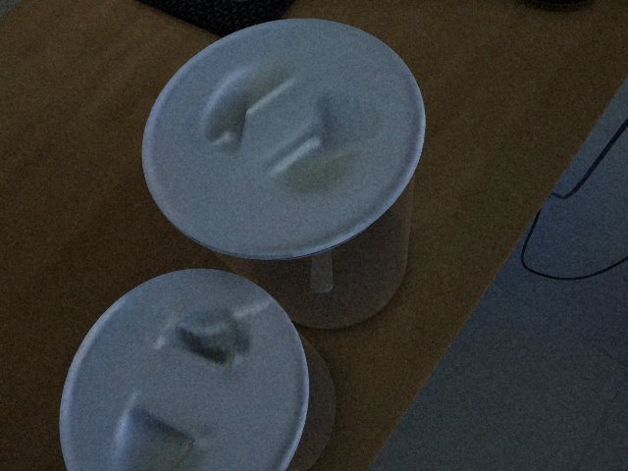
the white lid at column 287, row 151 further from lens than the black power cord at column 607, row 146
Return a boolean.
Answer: False
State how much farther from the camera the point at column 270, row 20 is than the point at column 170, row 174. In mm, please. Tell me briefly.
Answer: 254 millimeters, approximately.
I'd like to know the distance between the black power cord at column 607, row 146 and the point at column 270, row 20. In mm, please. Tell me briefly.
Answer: Looks like 442 millimeters.
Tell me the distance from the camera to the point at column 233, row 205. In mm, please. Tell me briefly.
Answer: Roughly 178 millimeters.
